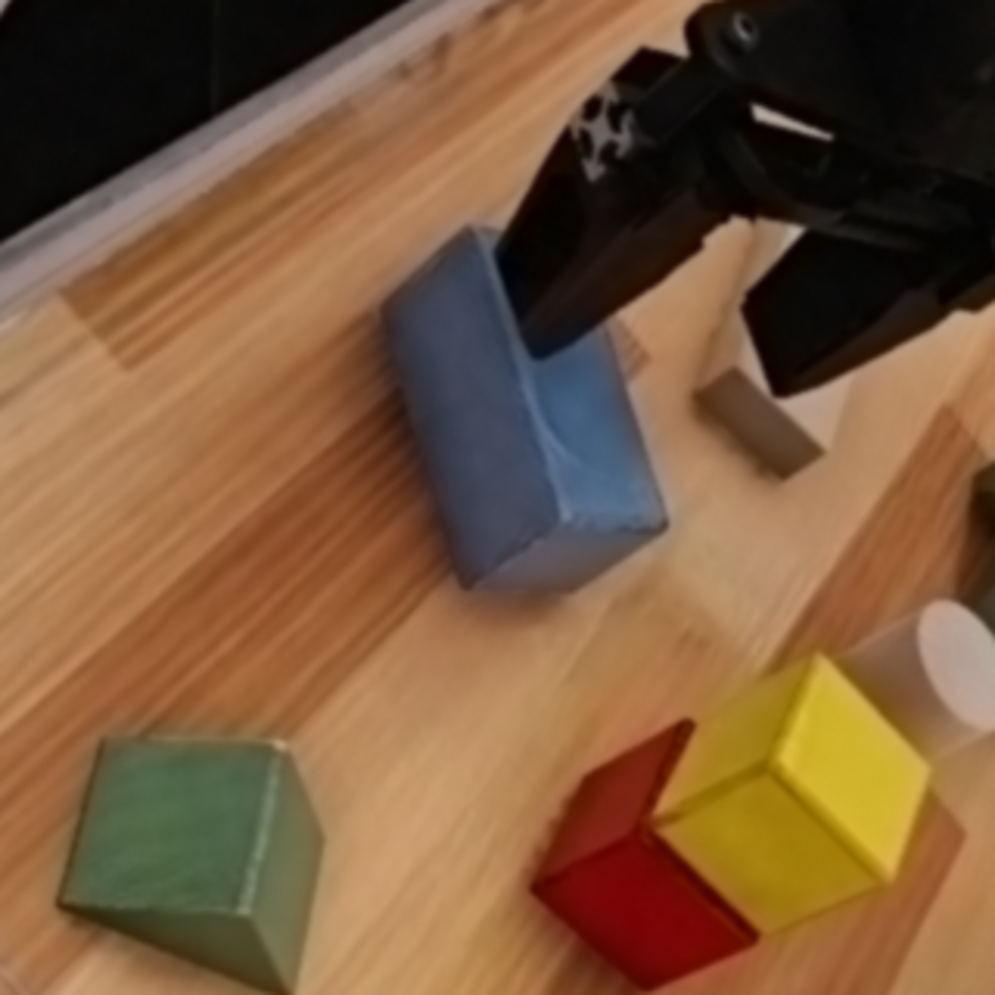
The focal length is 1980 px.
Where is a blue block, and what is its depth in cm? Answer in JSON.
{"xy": [583, 474], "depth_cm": 34.4}
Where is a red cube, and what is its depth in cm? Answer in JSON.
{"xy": [654, 887], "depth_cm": 32.6}
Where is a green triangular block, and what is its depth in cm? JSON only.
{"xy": [197, 831], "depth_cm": 28.4}
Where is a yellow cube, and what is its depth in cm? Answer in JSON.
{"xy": [757, 825], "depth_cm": 31.0}
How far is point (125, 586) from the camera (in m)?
0.309
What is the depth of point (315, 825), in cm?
30.8
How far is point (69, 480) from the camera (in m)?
0.310
